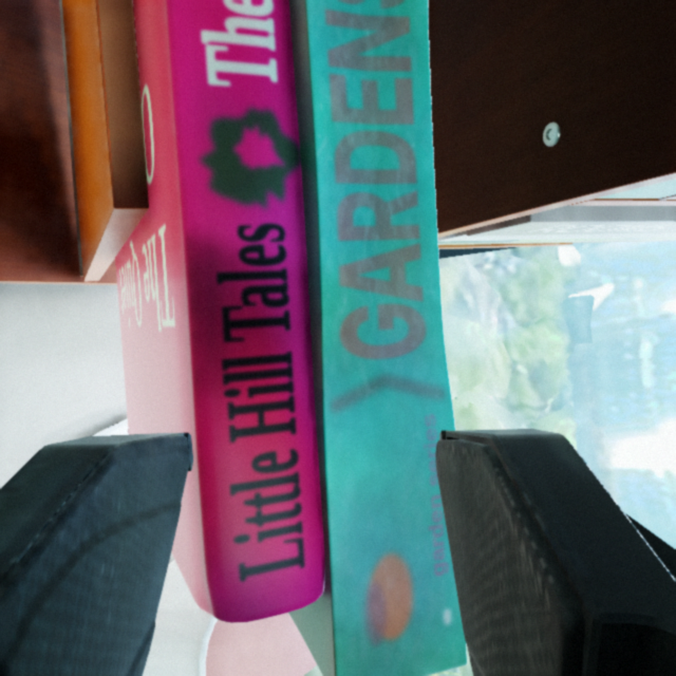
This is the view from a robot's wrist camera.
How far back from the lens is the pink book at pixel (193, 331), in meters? 0.127 m
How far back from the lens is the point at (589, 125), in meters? 0.188 m
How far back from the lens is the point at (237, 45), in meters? 0.128 m
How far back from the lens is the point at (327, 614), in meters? 0.138 m
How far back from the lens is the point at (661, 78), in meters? 0.165 m
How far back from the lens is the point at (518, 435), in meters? 0.063 m
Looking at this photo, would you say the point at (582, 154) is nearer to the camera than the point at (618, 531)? No
